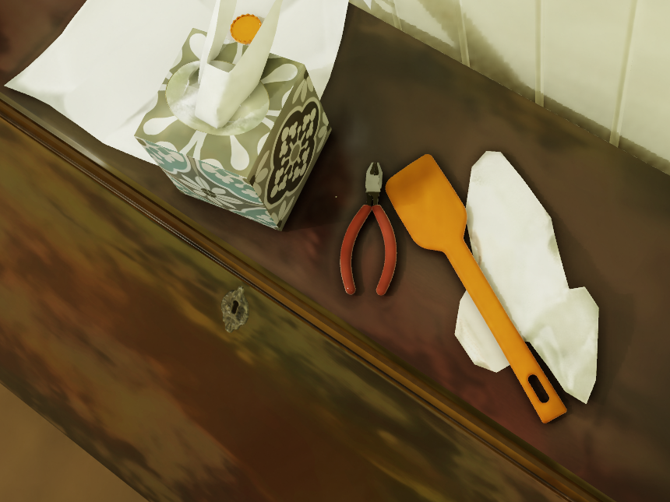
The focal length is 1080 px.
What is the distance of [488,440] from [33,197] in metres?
0.525

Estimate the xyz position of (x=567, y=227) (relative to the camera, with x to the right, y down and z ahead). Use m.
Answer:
(0.204, -0.021, 0.949)

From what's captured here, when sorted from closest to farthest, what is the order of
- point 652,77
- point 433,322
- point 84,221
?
point 652,77 < point 433,322 < point 84,221

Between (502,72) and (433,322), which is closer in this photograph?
(433,322)

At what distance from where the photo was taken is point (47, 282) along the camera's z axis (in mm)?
1142

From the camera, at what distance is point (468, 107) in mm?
1003

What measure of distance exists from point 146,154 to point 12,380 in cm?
35.8

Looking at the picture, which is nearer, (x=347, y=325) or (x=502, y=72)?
(x=347, y=325)

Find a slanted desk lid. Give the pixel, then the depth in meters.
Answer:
[113,303], 1.097 meters

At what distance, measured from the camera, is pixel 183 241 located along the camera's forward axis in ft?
3.324

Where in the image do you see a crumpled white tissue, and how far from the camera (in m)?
(494, 198), 0.965 m

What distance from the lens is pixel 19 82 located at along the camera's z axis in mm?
1094

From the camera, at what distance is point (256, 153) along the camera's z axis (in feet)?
2.873

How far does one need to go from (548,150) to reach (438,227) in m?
0.124

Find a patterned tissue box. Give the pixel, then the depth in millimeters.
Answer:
(280,156), 915 millimeters

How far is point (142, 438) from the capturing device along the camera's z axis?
1.145 m

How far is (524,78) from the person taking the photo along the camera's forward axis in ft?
3.337

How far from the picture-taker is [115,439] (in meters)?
1.171

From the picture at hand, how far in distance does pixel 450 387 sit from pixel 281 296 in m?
0.173

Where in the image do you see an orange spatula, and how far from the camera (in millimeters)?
(435, 221), 960 millimeters

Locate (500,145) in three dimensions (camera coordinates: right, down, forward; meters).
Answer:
(0.151, -0.097, 0.985)
